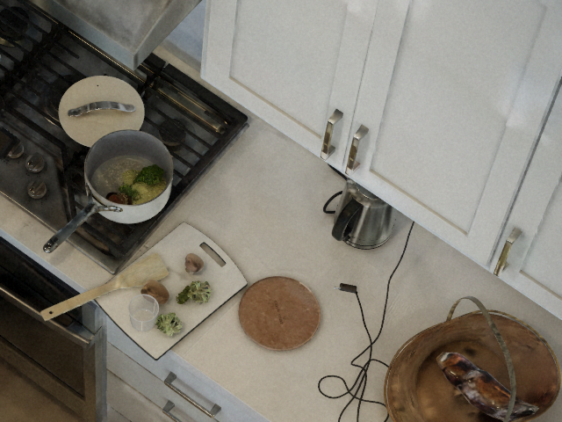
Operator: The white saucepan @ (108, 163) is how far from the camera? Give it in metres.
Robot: 4.24 m
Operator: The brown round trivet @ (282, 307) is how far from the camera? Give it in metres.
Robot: 4.16 m
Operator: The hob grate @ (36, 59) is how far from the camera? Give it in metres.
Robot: 4.38 m
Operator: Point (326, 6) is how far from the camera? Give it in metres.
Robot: 3.35 m
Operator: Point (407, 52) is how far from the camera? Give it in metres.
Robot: 3.30 m
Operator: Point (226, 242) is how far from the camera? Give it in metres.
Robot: 4.24 m
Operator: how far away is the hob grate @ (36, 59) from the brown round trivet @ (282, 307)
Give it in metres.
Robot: 0.86 m
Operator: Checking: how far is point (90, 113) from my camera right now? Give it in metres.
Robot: 4.30 m
